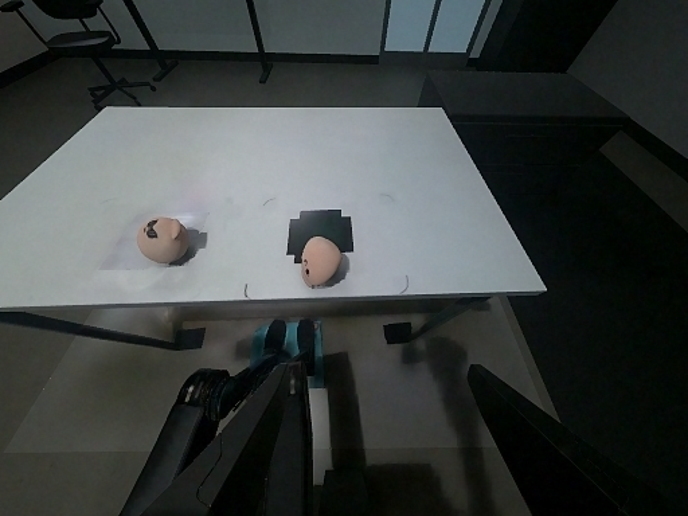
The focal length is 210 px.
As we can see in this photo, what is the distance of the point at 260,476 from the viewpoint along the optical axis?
0.072 m

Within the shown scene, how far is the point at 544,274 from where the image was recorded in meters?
1.289

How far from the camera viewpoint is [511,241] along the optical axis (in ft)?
1.628

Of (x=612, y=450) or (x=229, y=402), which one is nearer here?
(x=229, y=402)

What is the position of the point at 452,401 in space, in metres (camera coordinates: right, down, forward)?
(0.490, 0.648, 0.950)

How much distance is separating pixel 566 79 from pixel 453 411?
72.10 inches

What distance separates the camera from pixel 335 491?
0.657 m

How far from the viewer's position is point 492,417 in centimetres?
8.5

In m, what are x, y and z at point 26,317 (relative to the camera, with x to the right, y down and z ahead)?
(-0.801, 0.151, 0.529)

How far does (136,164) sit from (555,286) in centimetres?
202.3

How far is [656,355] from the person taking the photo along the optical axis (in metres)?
1.061

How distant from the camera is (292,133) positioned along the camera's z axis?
0.716m

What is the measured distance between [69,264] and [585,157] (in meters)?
2.030

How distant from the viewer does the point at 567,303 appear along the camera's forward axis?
119.7cm

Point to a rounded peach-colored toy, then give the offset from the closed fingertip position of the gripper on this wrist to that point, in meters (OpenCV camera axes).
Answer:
(325, 255), offset (-0.049, -0.059, 0.271)

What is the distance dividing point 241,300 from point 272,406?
1.231ft

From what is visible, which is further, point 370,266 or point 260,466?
point 370,266
